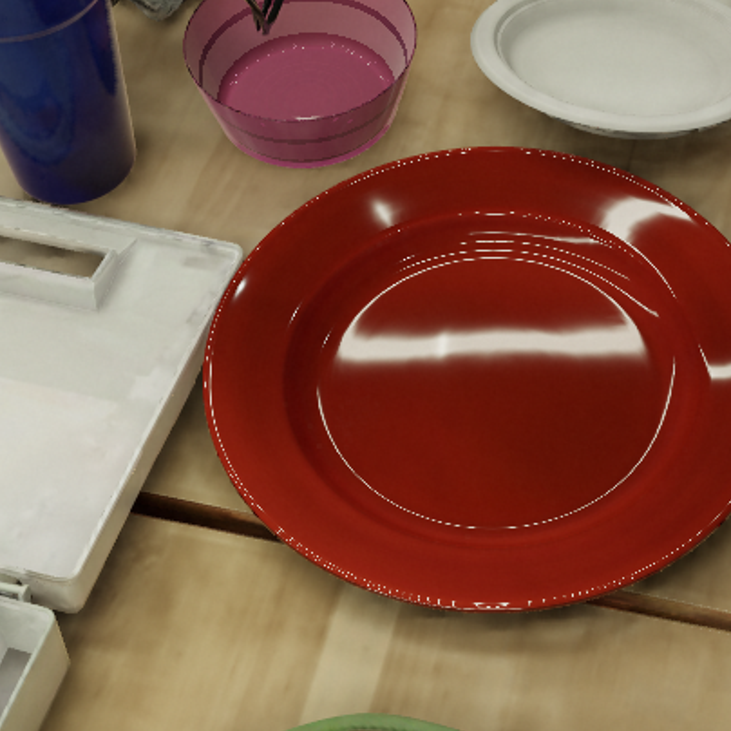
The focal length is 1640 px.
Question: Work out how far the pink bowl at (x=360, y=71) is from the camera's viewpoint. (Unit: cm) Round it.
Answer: The pink bowl at (x=360, y=71) lies at roughly 88 cm from the camera.

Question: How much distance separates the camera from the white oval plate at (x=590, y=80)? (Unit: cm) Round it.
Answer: The white oval plate at (x=590, y=80) is at a depth of 83 cm.

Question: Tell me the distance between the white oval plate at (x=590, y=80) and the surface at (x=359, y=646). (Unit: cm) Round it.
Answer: A straight line from the white oval plate at (x=590, y=80) to the surface at (x=359, y=646) would be 32 cm long.

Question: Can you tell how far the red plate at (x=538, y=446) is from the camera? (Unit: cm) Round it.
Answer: The z-distance from the camera to the red plate at (x=538, y=446) is 73 cm.

